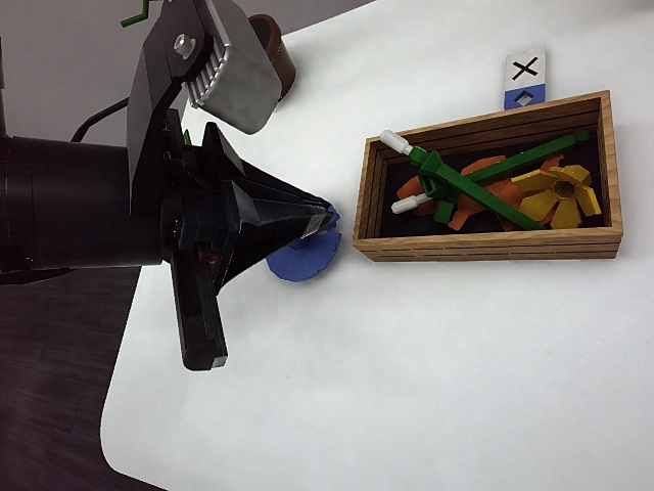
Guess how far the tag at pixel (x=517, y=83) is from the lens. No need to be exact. Approximately 26 centimeters
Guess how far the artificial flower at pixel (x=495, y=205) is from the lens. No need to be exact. Approximately 21 centimeters
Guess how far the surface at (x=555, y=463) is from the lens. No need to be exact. Approximately 18 centimeters
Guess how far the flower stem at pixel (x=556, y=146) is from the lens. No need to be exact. Approximately 22 centimeters
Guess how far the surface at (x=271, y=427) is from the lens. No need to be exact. Approximately 27 centimeters
